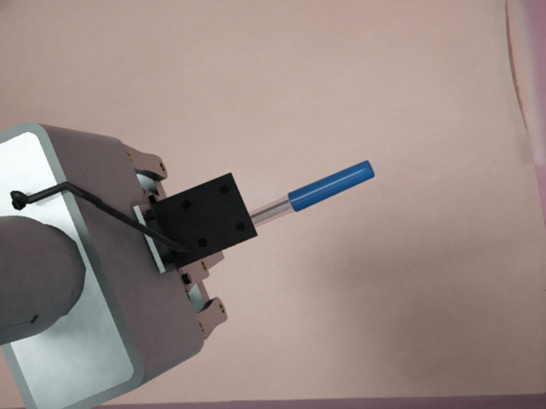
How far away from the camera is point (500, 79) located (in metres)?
0.860

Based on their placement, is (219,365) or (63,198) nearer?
(63,198)

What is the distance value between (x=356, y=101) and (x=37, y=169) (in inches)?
15.00

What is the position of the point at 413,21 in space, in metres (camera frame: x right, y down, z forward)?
(0.081, -0.106, 0.871)

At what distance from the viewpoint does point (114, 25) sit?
34.31 inches

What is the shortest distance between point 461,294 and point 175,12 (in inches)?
9.13

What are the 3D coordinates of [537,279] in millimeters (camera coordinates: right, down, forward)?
(148, 42, 841)

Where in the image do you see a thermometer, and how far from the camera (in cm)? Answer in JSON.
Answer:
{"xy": [309, 195], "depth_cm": 69.6}

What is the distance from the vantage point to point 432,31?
2.852 ft

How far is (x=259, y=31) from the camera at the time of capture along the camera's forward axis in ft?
2.856

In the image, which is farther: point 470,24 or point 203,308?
point 470,24

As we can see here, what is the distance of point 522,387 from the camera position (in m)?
0.830

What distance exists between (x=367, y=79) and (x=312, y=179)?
6.7cm

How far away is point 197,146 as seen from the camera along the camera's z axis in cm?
85.7

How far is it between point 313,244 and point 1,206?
1.169 feet

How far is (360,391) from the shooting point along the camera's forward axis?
829 mm

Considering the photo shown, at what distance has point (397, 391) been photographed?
0.829 metres

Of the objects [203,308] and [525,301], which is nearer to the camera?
[203,308]
